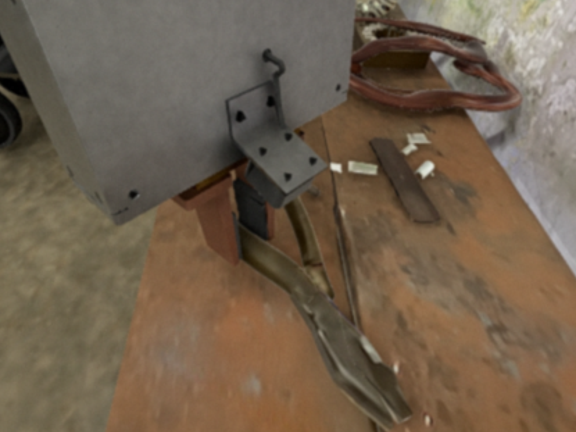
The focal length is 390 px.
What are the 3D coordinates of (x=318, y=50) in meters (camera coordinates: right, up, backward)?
(0.014, 0.078, -0.185)

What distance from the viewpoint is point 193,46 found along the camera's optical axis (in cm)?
13.5

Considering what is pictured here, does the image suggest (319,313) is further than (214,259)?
No

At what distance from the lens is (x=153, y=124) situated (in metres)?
0.137

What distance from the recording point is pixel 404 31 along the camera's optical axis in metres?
0.558

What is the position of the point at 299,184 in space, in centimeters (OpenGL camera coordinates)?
(0.4, 1.3, -16.4)

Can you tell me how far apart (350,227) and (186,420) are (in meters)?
0.192

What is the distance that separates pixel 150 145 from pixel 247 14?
2.42 inches

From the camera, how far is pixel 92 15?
10.7cm

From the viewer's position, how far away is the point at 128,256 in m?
0.842

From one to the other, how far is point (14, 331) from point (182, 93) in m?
0.784

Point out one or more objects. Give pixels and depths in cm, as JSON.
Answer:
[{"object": "reddish copper wire coil", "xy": [405, 102], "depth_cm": 44.2}, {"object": "dark brown flat strip", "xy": [408, 200], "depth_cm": 35.9}]

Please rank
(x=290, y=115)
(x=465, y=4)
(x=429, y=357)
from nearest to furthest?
(x=290, y=115) → (x=429, y=357) → (x=465, y=4)

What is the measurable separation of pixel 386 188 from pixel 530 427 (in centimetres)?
20.8

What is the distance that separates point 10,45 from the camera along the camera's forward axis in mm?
124

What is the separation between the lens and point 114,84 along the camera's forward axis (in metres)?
0.120

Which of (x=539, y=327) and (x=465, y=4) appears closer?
(x=539, y=327)

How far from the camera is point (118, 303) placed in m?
0.765
